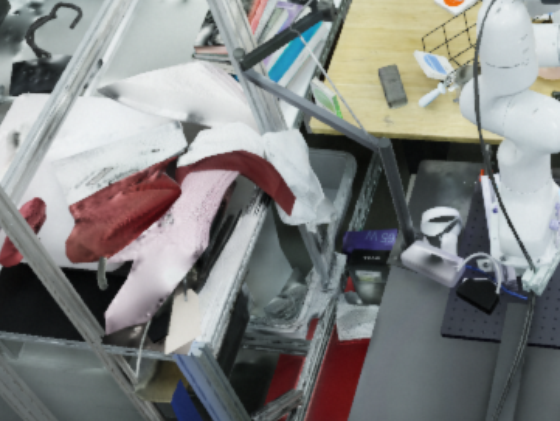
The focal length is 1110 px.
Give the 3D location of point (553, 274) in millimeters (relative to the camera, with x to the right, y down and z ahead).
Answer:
(602, 141, 2392)

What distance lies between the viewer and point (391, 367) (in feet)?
7.780

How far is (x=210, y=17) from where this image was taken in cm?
297.2

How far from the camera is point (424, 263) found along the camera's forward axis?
96.56 inches

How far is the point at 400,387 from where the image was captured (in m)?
2.335

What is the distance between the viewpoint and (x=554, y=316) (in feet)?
7.629

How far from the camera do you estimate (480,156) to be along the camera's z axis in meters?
3.568

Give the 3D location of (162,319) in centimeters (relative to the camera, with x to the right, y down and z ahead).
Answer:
(-26.4, 24.8, 259.3)

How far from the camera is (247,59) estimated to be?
2.486 metres

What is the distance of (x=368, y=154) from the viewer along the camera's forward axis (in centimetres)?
368.8

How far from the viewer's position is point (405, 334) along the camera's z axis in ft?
7.915
